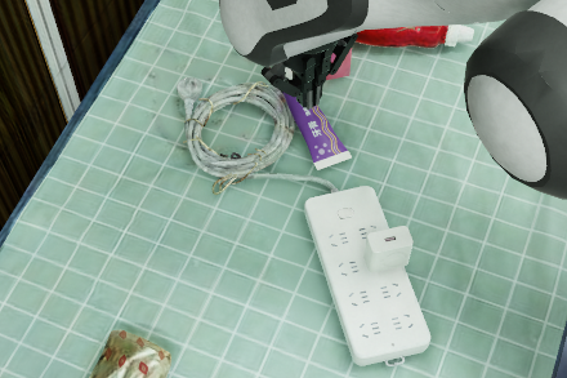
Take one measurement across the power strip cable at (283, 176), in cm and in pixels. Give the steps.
Physical size: about 11.0 cm
Edge pixels: (251, 173), (332, 183)
Size in pixels = sqrt((332 - 251)^2 + (183 - 173)^2) = 82 px
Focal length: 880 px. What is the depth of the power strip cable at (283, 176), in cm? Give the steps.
Depth = focal length * physical size / size in pixels = 880 * 11.0 / 82 = 118.0 cm
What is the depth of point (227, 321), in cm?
110.1
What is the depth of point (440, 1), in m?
0.592
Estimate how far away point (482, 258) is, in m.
1.105
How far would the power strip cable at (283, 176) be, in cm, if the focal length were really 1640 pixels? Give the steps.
Depth = focal length * physical size / size in pixels = 1640 * 11.0 / 82 = 220.0 cm
